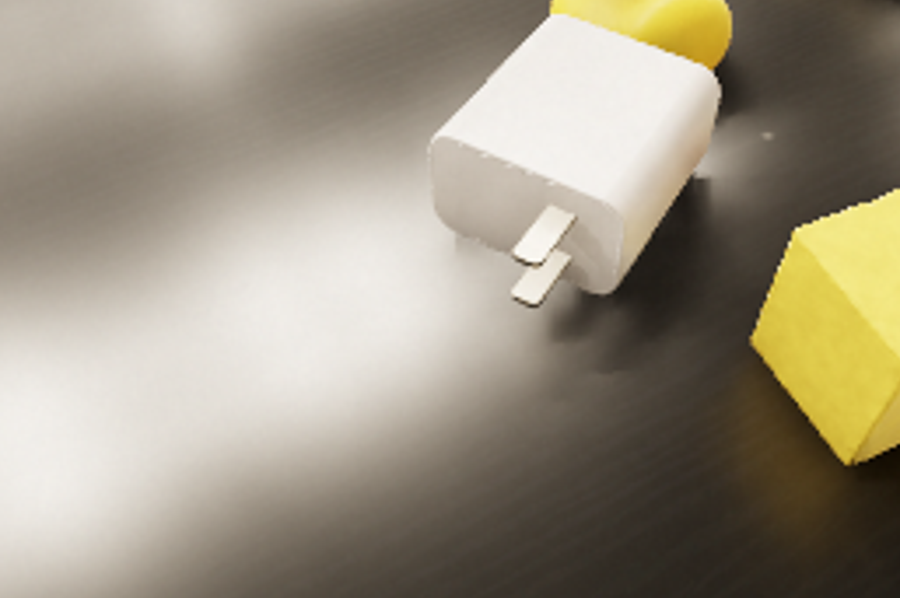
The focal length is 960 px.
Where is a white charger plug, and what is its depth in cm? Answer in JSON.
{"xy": [586, 194], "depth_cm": 18.7}
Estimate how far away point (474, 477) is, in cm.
18.1
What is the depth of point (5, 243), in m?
0.208
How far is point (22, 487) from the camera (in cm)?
17.4
